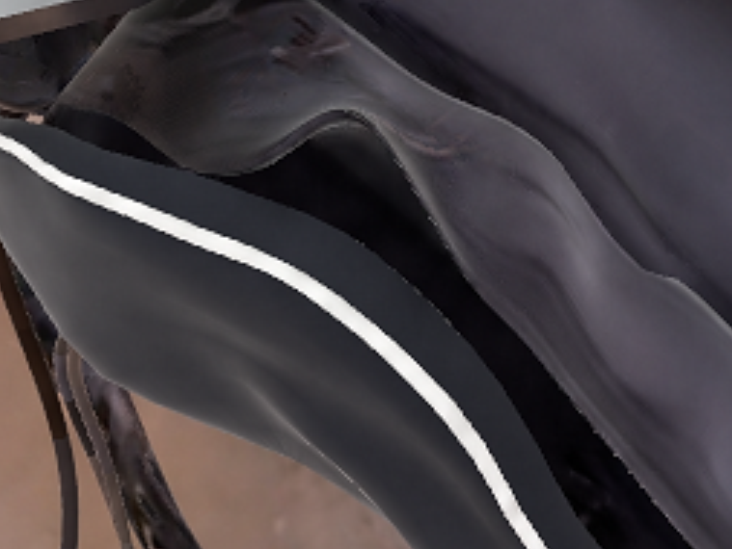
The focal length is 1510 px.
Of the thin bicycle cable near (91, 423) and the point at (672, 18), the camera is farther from the thin bicycle cable near (91, 423).
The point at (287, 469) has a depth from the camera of 1.036 m.
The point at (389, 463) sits 0.230 m from the camera.
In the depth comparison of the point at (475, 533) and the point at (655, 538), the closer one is the point at (475, 533).
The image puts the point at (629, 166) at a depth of 0.251 m.
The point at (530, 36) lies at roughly 0.242 m from the camera.
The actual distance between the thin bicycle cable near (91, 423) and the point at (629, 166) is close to 0.350 m.
